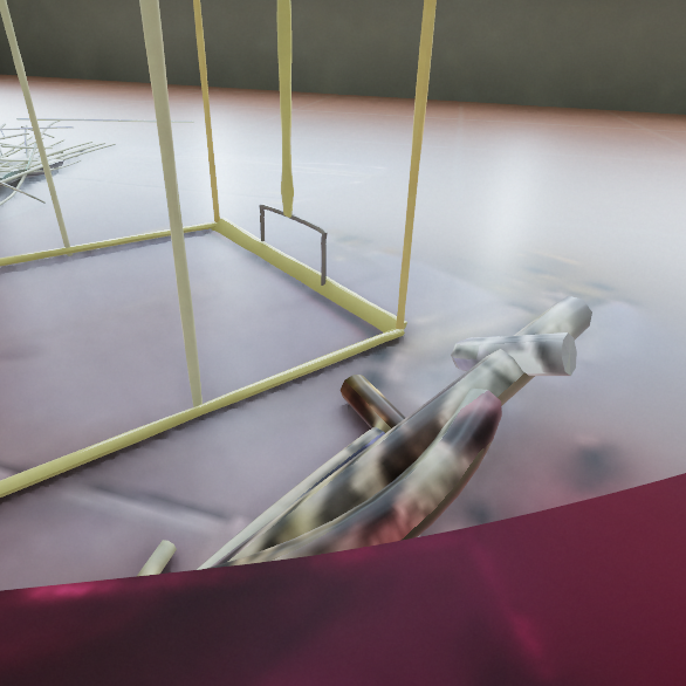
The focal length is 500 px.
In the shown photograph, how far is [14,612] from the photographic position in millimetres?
80

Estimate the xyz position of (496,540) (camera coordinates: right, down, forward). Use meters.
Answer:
(0.036, 0.046, 0.117)

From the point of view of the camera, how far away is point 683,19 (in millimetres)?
1326

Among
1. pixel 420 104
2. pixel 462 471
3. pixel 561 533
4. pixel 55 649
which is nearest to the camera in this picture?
pixel 55 649

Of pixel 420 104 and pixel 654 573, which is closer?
pixel 654 573

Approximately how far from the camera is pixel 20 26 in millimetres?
1870

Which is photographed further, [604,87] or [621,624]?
[604,87]

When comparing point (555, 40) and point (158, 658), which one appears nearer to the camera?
point (158, 658)

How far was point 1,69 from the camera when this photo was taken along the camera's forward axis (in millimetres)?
1981

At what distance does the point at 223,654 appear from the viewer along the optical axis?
0.083 meters

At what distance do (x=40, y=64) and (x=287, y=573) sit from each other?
2430 mm

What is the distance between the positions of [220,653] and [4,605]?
3.6 cm

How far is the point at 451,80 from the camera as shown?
1544 millimetres

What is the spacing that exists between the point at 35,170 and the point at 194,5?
311 mm

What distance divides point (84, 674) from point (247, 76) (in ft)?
6.309

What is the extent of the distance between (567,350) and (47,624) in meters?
0.167

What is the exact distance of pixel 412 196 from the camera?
24.8cm

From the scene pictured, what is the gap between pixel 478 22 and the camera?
1.456 meters

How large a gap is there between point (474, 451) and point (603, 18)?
65.34 inches

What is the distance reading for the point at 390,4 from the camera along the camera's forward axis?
1496 millimetres

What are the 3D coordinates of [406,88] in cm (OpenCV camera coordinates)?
(20.0, -80.2, 159.1)

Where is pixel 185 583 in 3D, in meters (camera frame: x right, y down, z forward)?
(-0.030, 0.045, 0.092)

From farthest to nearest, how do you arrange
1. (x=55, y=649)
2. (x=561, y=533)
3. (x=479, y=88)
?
(x=479, y=88)
(x=561, y=533)
(x=55, y=649)
